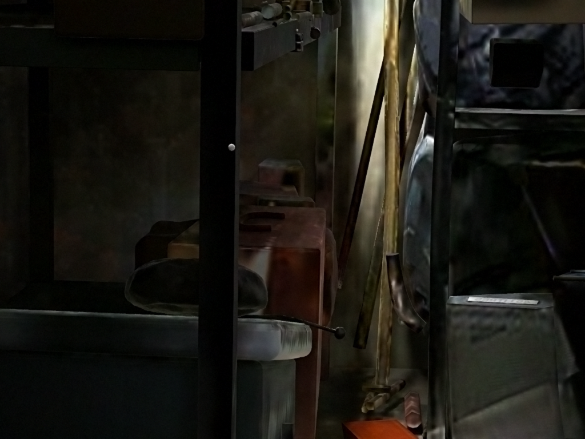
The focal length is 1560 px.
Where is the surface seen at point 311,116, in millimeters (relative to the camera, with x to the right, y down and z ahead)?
(39, -210, 3185)

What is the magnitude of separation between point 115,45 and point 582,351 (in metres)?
1.302

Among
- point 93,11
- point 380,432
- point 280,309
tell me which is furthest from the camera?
point 380,432

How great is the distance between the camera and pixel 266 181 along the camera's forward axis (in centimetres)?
285.6

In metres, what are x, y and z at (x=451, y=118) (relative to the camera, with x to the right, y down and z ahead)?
(0.264, -0.169, 2.601)

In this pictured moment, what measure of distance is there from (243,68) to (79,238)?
67.91 inches

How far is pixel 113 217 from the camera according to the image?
325.5 centimetres

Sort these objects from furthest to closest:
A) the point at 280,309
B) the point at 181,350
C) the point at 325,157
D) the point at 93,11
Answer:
the point at 325,157
the point at 280,309
the point at 181,350
the point at 93,11

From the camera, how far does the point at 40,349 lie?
5.591 feet

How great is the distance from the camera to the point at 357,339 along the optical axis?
3105 mm

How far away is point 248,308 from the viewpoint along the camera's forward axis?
69.65 inches

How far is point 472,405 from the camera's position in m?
2.663

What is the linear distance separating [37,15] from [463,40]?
735 mm

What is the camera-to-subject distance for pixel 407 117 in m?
3.083

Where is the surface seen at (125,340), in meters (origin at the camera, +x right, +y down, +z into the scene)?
(-0.180, 0.131, 1.686)

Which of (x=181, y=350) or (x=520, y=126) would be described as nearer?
(x=181, y=350)

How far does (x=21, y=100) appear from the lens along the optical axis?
3189 mm

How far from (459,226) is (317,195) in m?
0.465

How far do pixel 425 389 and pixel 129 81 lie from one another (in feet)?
2.851

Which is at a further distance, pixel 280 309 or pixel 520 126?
pixel 520 126

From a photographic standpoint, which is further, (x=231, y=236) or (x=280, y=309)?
(x=280, y=309)

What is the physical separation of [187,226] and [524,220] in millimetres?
613

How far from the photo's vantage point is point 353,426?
256.9cm
